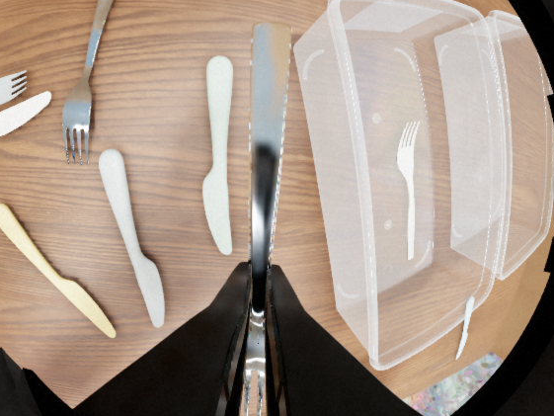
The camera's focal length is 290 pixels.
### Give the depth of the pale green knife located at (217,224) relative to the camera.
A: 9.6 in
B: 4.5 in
A: 9.6 in

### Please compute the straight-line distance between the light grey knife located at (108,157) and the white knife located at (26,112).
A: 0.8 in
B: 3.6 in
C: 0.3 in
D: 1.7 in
B: 3.6 in

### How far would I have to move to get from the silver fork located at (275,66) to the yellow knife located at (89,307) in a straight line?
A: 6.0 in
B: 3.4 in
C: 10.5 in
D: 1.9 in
C: 10.5 in

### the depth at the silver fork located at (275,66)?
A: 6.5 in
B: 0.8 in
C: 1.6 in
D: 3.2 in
D: 3.2 in

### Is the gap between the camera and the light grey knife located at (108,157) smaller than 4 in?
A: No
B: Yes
A: No

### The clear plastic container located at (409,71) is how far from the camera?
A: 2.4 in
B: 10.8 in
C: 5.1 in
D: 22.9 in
B: 10.8 in

